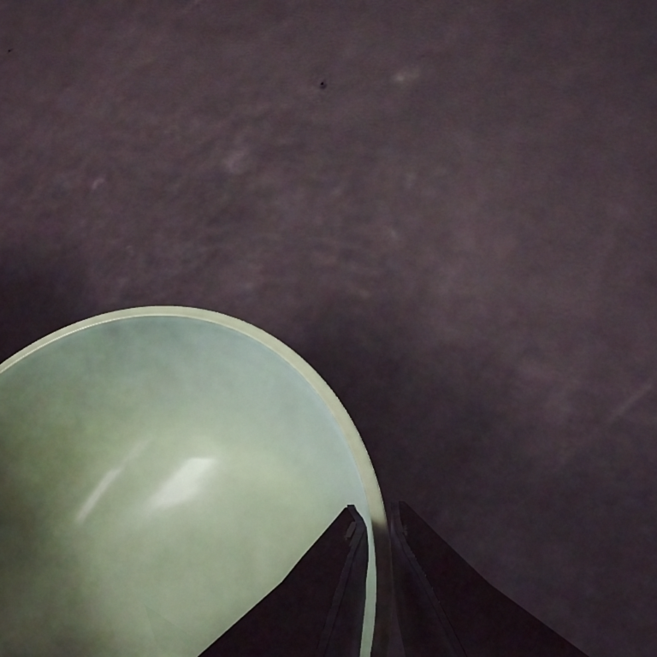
which is nearer, the surface at [446, 591] or the surface at [186, 3]
the surface at [446, 591]
which is nearer, the surface at [581, 414] or the surface at [599, 10]
the surface at [581, 414]
which is nearer, the surface at [13, 53] or the surface at [554, 523]
the surface at [554, 523]
So how far away from us is the surface at [71, 32] in this picture? Roughly is fine.
0.37 meters
Quick check: how far is the surface at [554, 523] from the surface at [13, 53]? Roughly is fine.
0.40 meters
